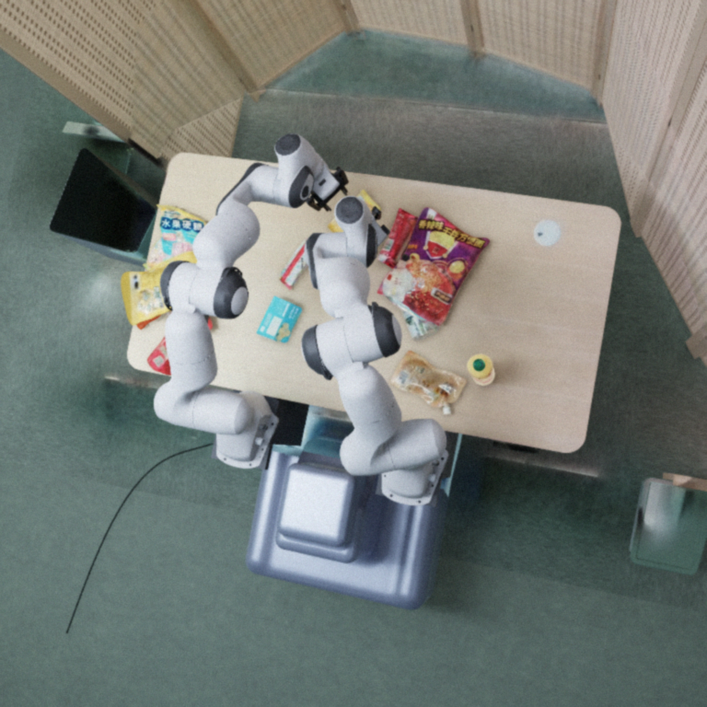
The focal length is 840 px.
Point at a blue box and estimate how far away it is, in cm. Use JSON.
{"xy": [286, 315], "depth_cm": 243.4}
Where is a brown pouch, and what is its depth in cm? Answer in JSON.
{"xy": [436, 381], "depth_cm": 232.3}
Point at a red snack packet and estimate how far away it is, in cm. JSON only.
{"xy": [397, 248], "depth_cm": 240.0}
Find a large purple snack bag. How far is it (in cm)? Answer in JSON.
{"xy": [434, 270], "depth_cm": 233.9}
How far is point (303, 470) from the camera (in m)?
2.371
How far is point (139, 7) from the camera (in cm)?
247.9
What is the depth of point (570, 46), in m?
2.799
